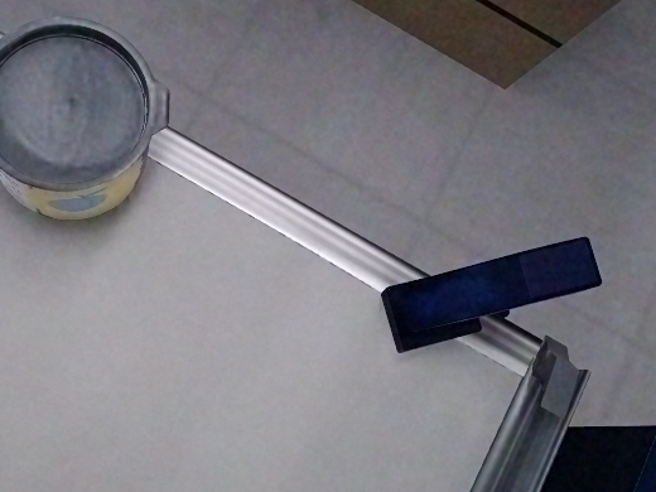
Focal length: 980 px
### Of point (348, 433) and point (520, 228), which is a longer way from the camera?
A) point (348, 433) B) point (520, 228)
B

### Point (43, 29) — depth?
A) 18.7 cm B) 10.0 cm C) 34.7 cm
C

### How far does point (192, 300) lie from the point of view of this shot?
A) 18.5 cm B) 39.5 cm C) 84.5 cm
B

### Estimate how far from the lens point (384, 345) is.
A) 26.6 cm B) 40.9 cm
B

### Taking depth into account, what's the distance between point (348, 433) and point (43, 29)?
A) 32.4 cm B) 19.6 cm
B

### Point (192, 300) from point (445, 312), distance?
A) 10.2 cm B) 5.1 cm
A

